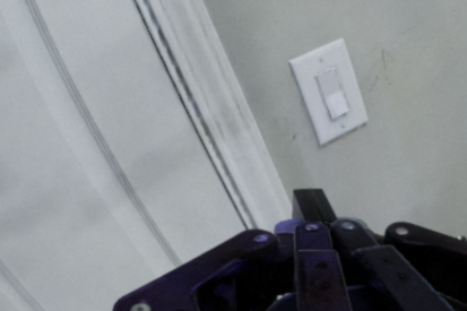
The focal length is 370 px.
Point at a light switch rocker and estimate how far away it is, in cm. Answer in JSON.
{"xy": [337, 109], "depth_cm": 47.1}
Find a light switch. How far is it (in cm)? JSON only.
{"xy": [330, 54], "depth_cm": 44.8}
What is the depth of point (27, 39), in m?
0.372
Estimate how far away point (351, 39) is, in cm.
45.5
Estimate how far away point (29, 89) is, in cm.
38.7
